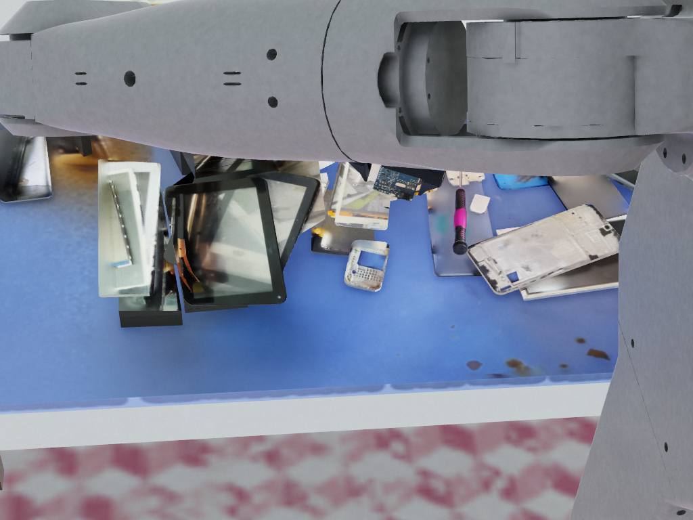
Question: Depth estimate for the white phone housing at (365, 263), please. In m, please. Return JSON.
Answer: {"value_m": 1.50}

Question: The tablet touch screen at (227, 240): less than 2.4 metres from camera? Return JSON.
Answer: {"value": true}

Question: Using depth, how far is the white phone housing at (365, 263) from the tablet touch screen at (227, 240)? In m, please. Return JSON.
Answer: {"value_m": 0.16}

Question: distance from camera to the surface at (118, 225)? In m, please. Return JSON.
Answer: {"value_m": 1.48}

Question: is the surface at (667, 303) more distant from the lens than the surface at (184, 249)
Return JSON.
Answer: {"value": false}

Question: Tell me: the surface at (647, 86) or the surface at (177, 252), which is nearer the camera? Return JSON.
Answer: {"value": "surface at (647, 86)"}

